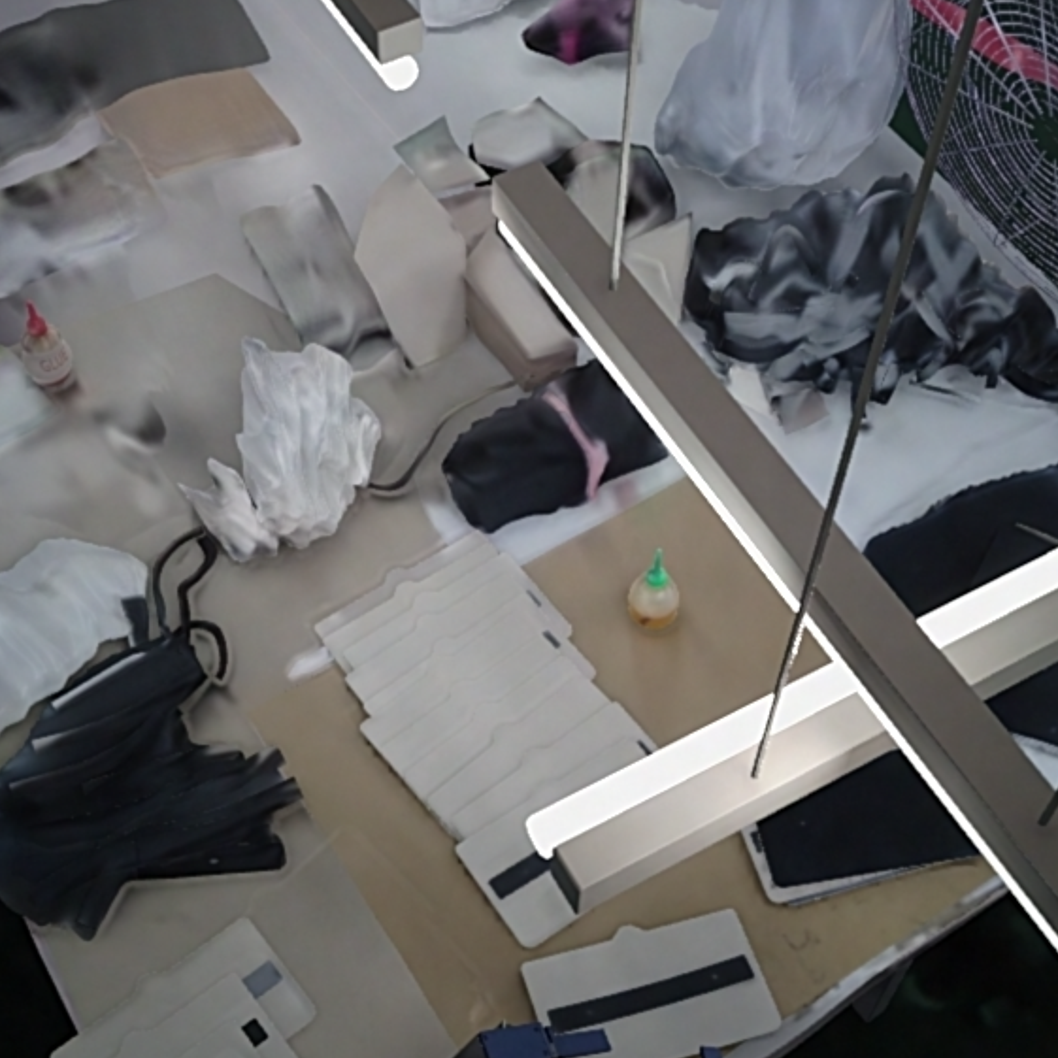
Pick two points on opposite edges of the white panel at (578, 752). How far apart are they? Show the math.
True size ≈ 23.8 cm
Opposite edges: (477, 798), (638, 726)
Size in the image = √((638 - 477)² + (798 - 726)²) = 176 px
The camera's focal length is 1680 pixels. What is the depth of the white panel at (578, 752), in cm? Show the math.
Distance = focal length · true size / size in the image = 1680 · 23.8 / 176 = 227.2 cm
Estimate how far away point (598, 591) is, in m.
2.364
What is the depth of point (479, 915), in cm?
209.2
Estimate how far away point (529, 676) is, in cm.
227.0
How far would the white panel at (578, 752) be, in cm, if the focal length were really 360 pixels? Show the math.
Distance = focal length · true size / size in the image = 360 · 23.8 / 176 = 48.7 cm
